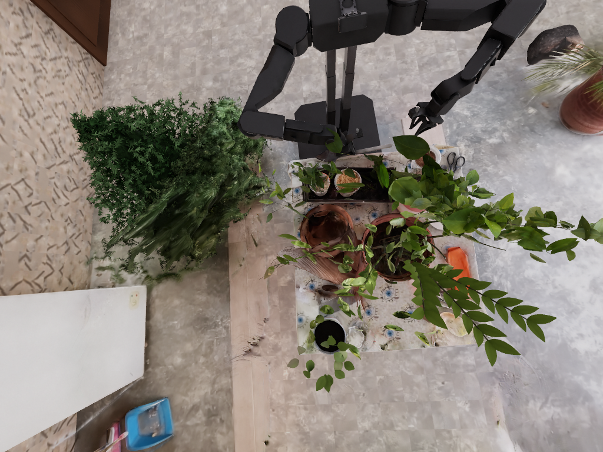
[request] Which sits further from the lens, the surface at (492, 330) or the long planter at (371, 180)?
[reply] The long planter at (371, 180)
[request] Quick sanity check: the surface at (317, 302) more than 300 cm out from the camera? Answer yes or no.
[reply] No
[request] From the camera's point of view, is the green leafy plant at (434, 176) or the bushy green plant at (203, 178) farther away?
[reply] The bushy green plant
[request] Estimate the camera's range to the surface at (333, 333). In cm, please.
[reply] 102.5 cm
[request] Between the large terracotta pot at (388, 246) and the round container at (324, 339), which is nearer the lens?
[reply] The large terracotta pot
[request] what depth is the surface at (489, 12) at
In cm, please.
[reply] 82.8 cm
